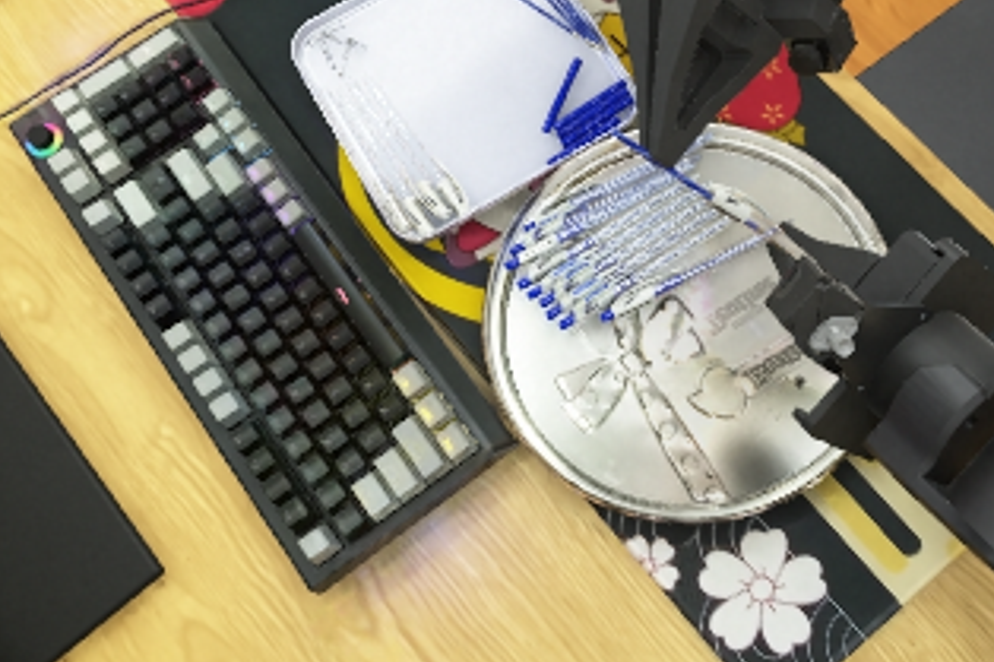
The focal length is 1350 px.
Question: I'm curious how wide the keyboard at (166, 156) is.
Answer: Approximately 14.9 centimeters.

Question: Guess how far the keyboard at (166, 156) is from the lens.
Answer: 88.7 centimeters from the camera.

